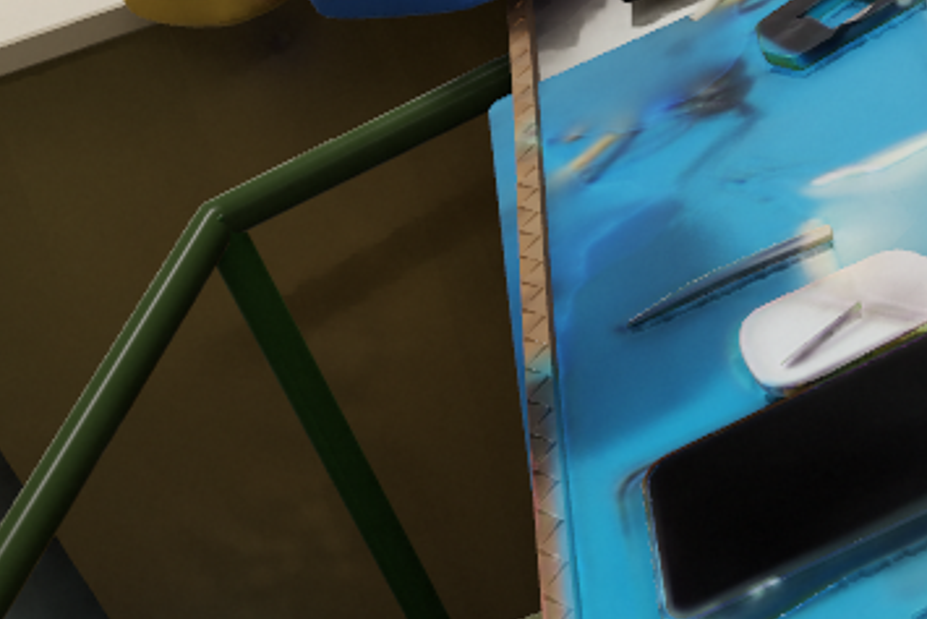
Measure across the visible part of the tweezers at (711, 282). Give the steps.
Actual size ≈ 7.7 cm
Endpoints: (634, 316), (832, 229)
Apparent size = sqrt((832 - 634)^2 + (316 - 229)^2) = 216 px
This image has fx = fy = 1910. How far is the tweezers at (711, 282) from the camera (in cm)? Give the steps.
Distance from the camera = focal length * actual size / apparent size = 1910 * 7.7 / 216 = 68.1 cm
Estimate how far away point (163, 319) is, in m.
0.89
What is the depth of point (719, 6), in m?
0.88
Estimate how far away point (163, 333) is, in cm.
89.2
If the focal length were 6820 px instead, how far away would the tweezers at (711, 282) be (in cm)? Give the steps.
Distance from the camera = focal length * actual size / apparent size = 6820 * 7.7 / 216 = 243.1 cm
